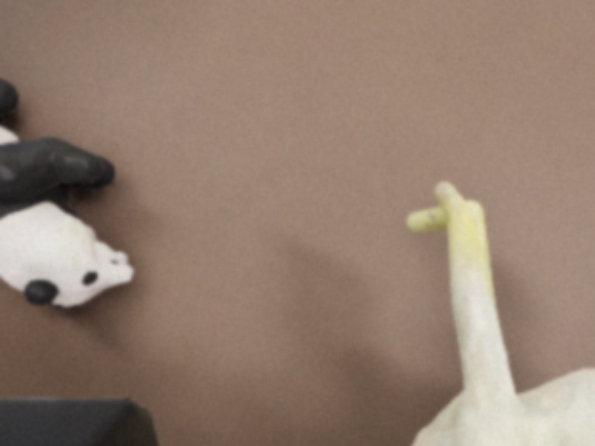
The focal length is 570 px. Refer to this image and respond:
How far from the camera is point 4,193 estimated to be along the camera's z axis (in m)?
0.200

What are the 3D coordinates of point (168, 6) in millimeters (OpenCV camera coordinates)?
(-49, -87, 252)

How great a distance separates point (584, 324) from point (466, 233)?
0.104 metres

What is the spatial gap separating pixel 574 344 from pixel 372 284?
8.0cm

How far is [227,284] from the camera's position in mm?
222

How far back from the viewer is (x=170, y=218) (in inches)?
9.10

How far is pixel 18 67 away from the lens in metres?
0.256

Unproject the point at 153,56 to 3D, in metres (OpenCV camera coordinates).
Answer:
(-0.055, -0.066, 0.248)

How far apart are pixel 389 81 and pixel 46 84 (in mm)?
136

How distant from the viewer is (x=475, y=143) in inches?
8.62

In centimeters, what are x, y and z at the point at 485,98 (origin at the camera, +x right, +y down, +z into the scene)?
(7.6, -5.0, 22.3)

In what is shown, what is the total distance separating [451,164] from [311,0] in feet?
0.294

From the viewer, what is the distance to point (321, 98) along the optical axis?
0.233 metres

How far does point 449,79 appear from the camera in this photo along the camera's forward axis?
22.7 centimetres

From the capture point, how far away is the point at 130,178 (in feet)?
0.779

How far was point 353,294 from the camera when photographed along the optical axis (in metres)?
0.213
